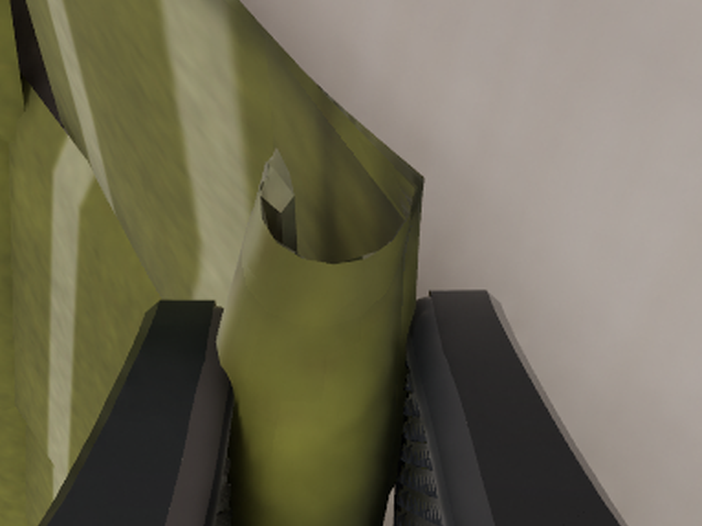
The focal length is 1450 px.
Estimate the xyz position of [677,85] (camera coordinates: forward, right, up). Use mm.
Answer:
(155, 34, 19)

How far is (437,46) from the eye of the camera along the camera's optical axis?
16.3cm

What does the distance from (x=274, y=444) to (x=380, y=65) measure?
0.083 m

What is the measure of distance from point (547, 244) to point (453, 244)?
0.50 inches

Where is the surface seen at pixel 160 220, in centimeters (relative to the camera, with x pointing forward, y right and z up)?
(15.5, -2.0, 0.4)

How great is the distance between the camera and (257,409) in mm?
93

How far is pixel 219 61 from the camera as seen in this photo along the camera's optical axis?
112mm

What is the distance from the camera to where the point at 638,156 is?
163mm

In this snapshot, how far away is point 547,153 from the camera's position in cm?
16.8

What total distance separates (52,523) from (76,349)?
128 millimetres

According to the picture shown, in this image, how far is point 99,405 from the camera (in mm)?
208

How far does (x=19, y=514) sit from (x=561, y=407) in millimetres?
123

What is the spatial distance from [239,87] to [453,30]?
5.4cm

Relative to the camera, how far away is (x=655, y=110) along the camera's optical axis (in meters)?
0.158

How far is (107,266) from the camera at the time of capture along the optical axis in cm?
18.3

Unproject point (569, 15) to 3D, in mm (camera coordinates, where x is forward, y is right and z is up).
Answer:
(154, 23, 26)

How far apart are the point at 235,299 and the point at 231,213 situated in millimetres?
39

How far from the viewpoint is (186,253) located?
0.153 m
